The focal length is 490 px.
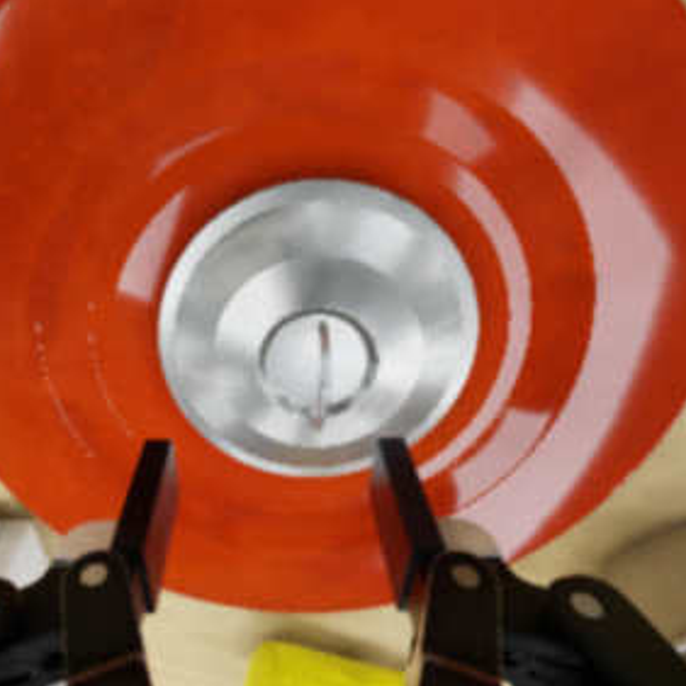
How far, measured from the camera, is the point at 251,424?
176 mm

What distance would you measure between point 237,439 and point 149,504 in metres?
0.085

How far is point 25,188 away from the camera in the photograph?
5.01 inches

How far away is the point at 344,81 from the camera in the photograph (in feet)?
0.447

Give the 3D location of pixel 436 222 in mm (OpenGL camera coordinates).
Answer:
(23, 35, -163)

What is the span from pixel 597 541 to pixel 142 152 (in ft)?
0.836

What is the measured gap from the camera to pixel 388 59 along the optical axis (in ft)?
0.437

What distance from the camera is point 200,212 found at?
0.489ft

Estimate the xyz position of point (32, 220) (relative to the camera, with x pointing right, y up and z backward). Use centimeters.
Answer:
(-9.5, 3.5, -13.2)

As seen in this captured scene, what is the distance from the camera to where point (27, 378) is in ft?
0.501

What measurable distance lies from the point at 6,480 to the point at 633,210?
0.751 feet

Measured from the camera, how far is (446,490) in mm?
208

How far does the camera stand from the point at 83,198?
135mm

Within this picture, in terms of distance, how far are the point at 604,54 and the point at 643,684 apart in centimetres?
13.4

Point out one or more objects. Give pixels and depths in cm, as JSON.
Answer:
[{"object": "silver pot lid", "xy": [293, 366], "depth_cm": 16.7}, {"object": "red plate", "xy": [587, 139], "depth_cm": 14.8}]

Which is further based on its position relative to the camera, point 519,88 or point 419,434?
point 419,434
